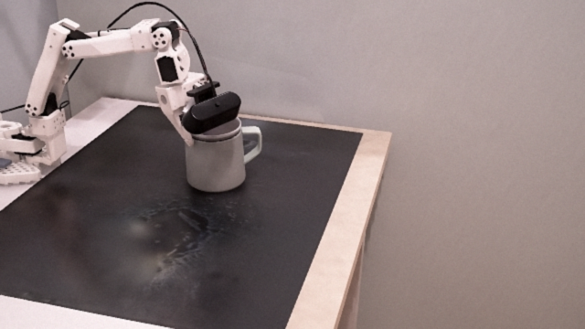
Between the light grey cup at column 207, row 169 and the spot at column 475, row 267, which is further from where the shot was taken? the spot at column 475, row 267
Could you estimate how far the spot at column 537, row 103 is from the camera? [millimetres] 1117 mm
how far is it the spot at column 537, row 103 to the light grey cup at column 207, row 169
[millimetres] 596 mm
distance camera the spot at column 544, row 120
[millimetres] 1127 mm
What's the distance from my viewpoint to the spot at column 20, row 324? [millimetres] 695 mm
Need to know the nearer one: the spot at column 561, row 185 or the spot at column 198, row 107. the spot at column 198, row 107
